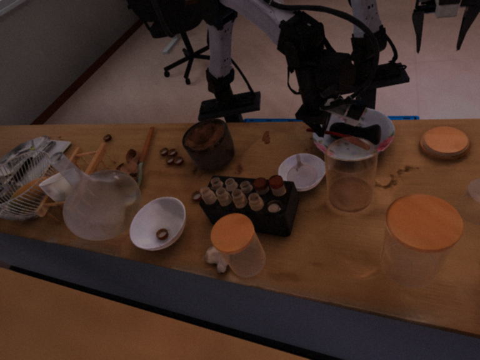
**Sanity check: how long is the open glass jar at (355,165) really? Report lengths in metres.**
Approx. 0.168 m

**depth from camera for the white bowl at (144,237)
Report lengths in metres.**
Approx. 0.760 m

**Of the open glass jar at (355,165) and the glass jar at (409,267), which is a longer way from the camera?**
The open glass jar

